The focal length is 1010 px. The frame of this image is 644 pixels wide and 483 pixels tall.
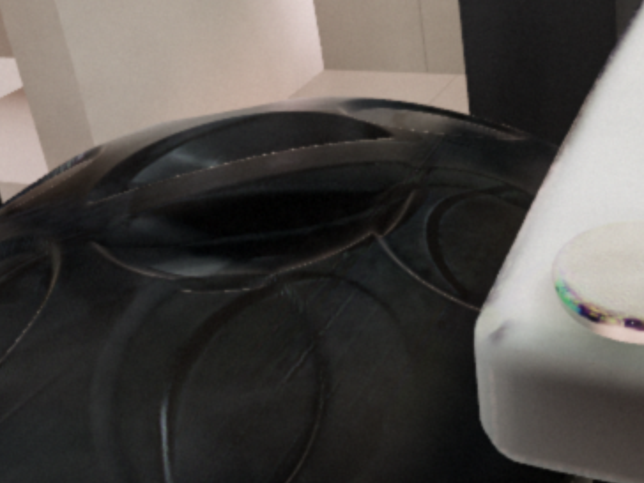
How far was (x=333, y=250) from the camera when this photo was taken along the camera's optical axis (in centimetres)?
55.3

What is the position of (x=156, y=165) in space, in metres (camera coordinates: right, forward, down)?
(-0.107, 0.667, -0.050)

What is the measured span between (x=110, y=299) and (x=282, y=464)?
133 millimetres

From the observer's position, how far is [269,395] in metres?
0.491

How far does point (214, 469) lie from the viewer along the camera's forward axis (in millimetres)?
475

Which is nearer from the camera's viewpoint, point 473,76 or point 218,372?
point 218,372

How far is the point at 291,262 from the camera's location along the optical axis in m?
0.552

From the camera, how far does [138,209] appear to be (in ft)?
1.943

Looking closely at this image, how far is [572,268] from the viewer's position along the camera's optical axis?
0.691 feet

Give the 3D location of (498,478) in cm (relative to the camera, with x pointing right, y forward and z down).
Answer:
(8.1, 46.8, 10.9)

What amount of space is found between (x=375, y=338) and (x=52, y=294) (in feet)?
0.590

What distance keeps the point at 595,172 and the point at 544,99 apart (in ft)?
2.132

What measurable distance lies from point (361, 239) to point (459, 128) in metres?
0.195

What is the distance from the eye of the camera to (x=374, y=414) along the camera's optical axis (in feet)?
1.567

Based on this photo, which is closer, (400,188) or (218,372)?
(218,372)

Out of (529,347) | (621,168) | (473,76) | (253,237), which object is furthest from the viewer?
(473,76)

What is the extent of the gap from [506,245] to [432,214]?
4.6cm

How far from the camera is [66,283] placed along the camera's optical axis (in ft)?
1.832

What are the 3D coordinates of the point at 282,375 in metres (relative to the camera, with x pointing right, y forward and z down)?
(-0.019, 0.497, 0.065)

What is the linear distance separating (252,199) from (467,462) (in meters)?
0.208

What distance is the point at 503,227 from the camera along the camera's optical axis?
22.82 inches

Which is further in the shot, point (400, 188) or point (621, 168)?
point (400, 188)

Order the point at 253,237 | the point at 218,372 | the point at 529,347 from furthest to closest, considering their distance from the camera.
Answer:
the point at 253,237
the point at 218,372
the point at 529,347
